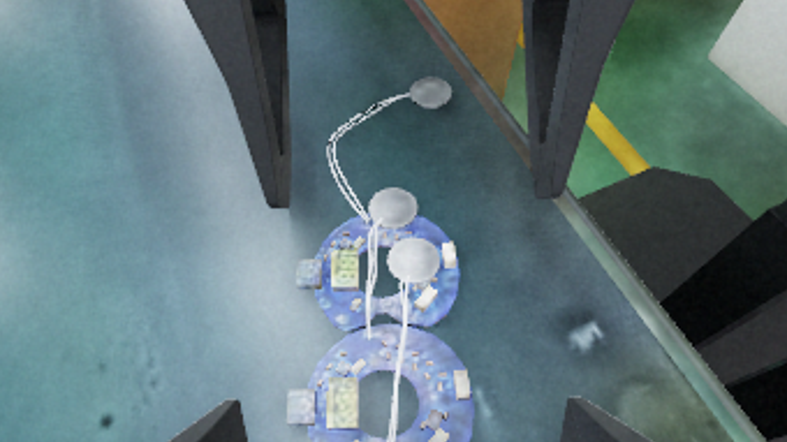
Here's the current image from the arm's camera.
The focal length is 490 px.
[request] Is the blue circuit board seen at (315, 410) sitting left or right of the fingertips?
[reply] Left, no doubt.
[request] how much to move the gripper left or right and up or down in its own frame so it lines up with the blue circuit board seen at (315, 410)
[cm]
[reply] Move 2 cm left and 2 cm down.
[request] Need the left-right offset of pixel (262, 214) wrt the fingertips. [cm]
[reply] It's 5 cm left.
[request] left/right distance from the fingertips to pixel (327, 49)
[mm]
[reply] Probably 31 mm left.
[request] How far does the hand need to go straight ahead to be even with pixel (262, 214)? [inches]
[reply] Around 3 in forward.
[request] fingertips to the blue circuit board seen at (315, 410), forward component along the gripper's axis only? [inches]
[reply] I'd say 1 in.
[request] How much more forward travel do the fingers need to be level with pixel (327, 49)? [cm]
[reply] Pixel (327, 49) is 16 cm ahead.
